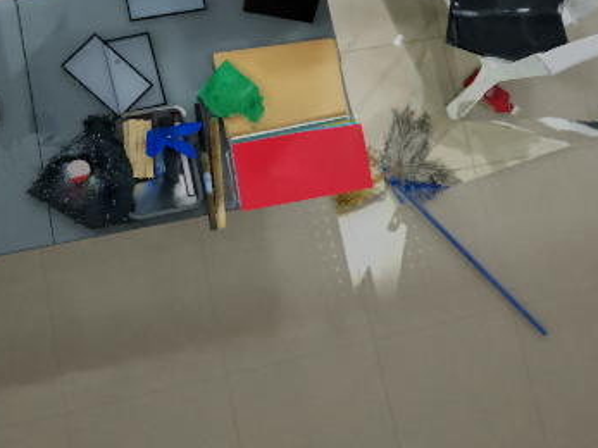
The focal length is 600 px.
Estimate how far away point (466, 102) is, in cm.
258.4
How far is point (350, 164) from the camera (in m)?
1.813
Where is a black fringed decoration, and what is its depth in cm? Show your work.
Location: (85, 199)
Endpoints: (60, 149), (134, 210)
Size in the image = sqrt((134 - 60)^2 + (210 - 149)^2) = 96 px
True size: about 27.8 cm
Distance from the camera = focal length * true size / size in the image = 600 * 27.8 / 96 = 173.8 cm
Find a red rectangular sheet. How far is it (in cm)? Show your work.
Location: (261, 174)
Endpoints: (234, 174), (366, 149)
Size in the image = sqrt((366 - 234)^2 + (174 - 149)^2) = 134 px
True size: about 40.6 cm
Distance from the camera = focal length * true size / size in the image = 600 * 40.6 / 134 = 181.8 cm
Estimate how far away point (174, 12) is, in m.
1.854
